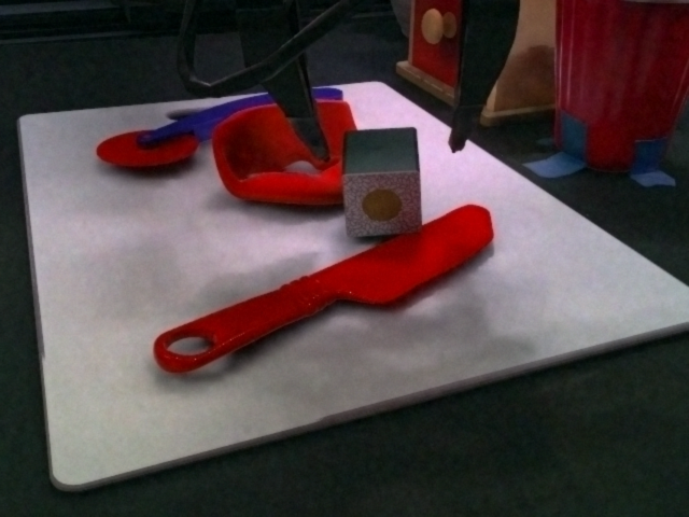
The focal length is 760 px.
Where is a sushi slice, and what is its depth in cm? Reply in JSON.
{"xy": [382, 192], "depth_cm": 35.5}
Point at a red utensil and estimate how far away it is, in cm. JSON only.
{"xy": [267, 311], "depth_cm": 30.5}
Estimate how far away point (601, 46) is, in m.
0.426
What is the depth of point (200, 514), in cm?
23.4
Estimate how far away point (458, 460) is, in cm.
25.6
